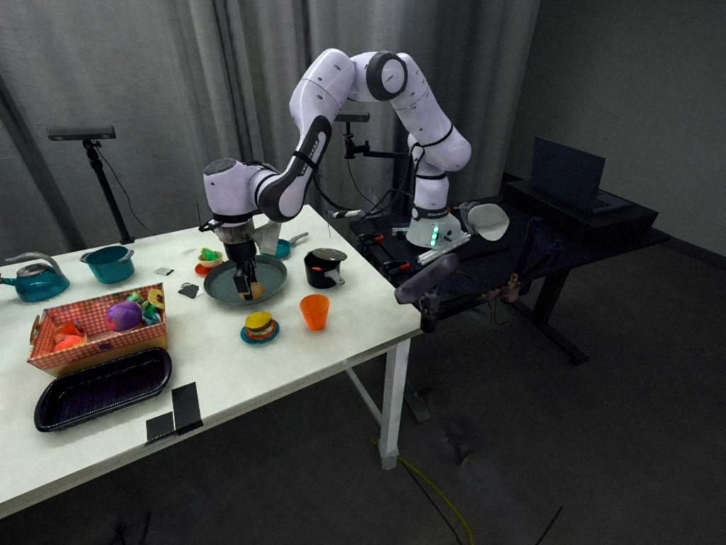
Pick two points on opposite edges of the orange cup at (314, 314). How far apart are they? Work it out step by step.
True size ≈ 9.9 cm
Endpoints: (314, 294), (314, 331)
Apparent size = 331 - 294 = 37 px
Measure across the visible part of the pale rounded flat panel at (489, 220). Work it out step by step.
True size ≈ 16.2 cm
Endpoints: (475, 206), (503, 234)
Apparent size = sqrt((503 - 475)^2 + (234 - 206)^2) = 40 px
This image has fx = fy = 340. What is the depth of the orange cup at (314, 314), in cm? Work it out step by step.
Depth = focal length * true size / apparent size = 340 * 9.9 / 37 = 91.0 cm
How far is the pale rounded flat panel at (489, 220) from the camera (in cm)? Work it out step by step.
Depth = focal length * true size / apparent size = 340 * 16.2 / 40 = 137.7 cm
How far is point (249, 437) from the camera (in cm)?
146.7
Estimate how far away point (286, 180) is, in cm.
74.0
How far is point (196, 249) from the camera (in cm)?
126.6
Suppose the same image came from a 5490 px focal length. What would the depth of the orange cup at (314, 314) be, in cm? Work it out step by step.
Depth = focal length * true size / apparent size = 5490 * 9.9 / 37 = 1468.9 cm
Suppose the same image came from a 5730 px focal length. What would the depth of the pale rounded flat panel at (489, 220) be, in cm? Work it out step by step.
Depth = focal length * true size / apparent size = 5730 * 16.2 / 40 = 2320.7 cm
